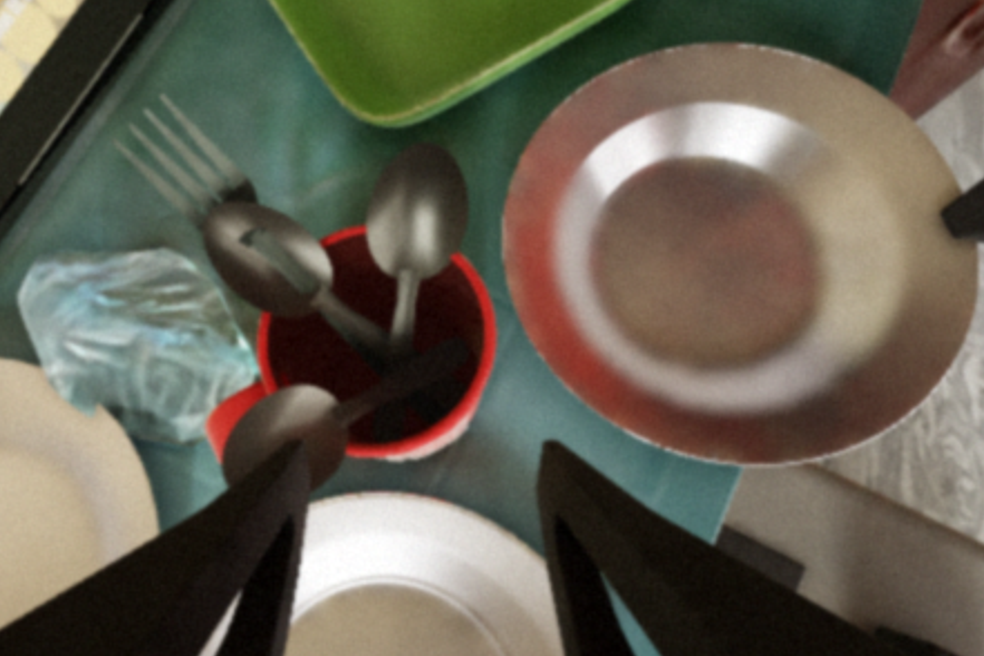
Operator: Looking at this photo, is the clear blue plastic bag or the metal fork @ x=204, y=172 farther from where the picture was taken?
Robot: The clear blue plastic bag is further away.
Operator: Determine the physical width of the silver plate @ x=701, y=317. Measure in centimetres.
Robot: 20.9 centimetres
